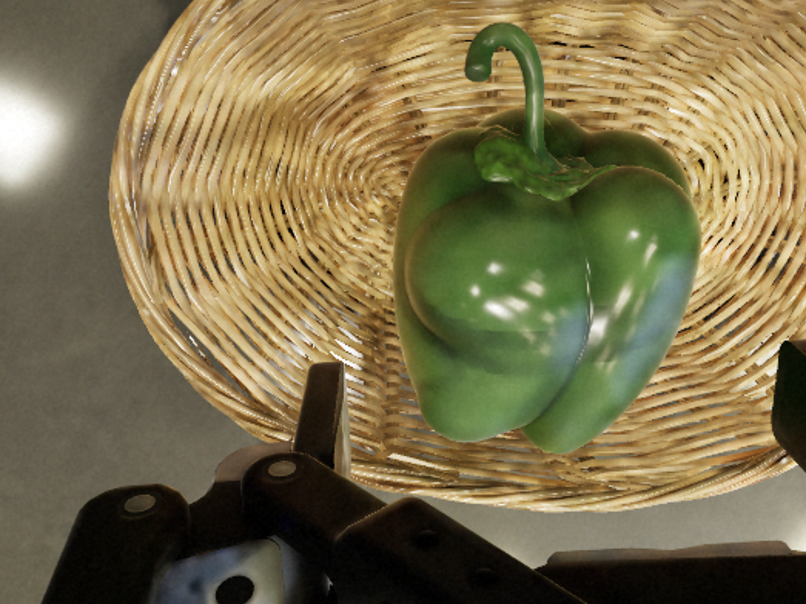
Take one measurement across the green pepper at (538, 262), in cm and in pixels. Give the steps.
True span ≈ 9.0 cm
Endpoints: (455, 440), (600, 131)
Span in the image = √((600 - 455)² + (440 - 131)²) = 341 px
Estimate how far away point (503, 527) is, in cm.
30.5
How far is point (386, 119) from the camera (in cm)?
24.8
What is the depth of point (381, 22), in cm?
21.9
